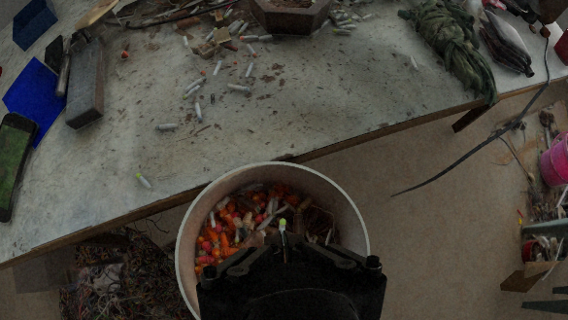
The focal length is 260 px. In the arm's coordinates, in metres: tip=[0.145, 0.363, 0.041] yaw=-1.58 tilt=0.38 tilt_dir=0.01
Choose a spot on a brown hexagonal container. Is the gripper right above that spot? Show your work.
Brown hexagonal container: at (271, 17)
Spot straight below the gripper: (279, 236)
Offset right in the picture ≈ 0.008 m (measured in the arm's xy plane; from this camera angle, the point appears left of the landing spot)
Offset up in the picture ≈ 0.264 m
Picture right, in the arm's axes = (cos(yaw), sin(yaw)) = (cos(-1.58), sin(-1.58)) = (-0.009, -1.000)
Picture up, in the arm's axes = (-sin(yaw), cos(yaw)) = (1.000, -0.009)
Move = offset right × picture right + offset up × picture up = 0.008 × (-0.009, -1.000) + 0.264 × (1.000, -0.009) = (0.264, -0.010) m
Target = tip + move = (0.145, 0.363) + (0.264, -0.010) = (0.409, 0.353) m
Distance to move = √(0.264² + (-0.010)²) = 0.264 m
Lined up (within 0.02 m)? 0.264 ≥ 0.02, so no
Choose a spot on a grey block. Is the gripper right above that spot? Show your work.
Grey block: at (82, 95)
Spot straight below the gripper: (279, 236)
Offset right in the picture ≈ -0.256 m
Offset up in the picture ≈ 0.187 m
Picture right, in the arm's axes = (cos(yaw), sin(yaw)) = (cos(-1.58), sin(-1.58)) = (-0.009, -1.000)
Picture up, in the arm's axes = (-sin(yaw), cos(yaw)) = (1.000, -0.009)
Move = offset right × picture right + offset up × picture up = -0.256 × (-0.009, -1.000) + 0.187 × (1.000, -0.009) = (0.189, 0.254) m
Target = tip + move = (0.145, 0.363) + (0.189, 0.254) = (0.334, 0.617) m
Distance to move = √(0.189² + 0.254²) = 0.317 m
Lined up (within 0.02 m)? 0.317 ≥ 0.02, so no
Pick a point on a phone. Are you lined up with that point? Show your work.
Phone: at (11, 139)
Spot straight below the gripper: (279, 236)
Offset right in the picture ≈ -0.409 m
Offset up in the picture ≈ 0.143 m
Picture right, in the arm's axes = (cos(yaw), sin(yaw)) = (cos(-1.58), sin(-1.58)) = (-0.009, -1.000)
Picture up, in the arm's axes = (-sin(yaw), cos(yaw)) = (1.000, -0.009)
Move = offset right × picture right + offset up × picture up = -0.409 × (-0.009, -1.000) + 0.143 × (1.000, -0.009) = (0.147, 0.408) m
Target = tip + move = (0.145, 0.363) + (0.147, 0.408) = (0.292, 0.771) m
Distance to move = √(0.147² + 0.408²) = 0.434 m
Lined up (within 0.02 m)? 0.434 ≥ 0.02, so no
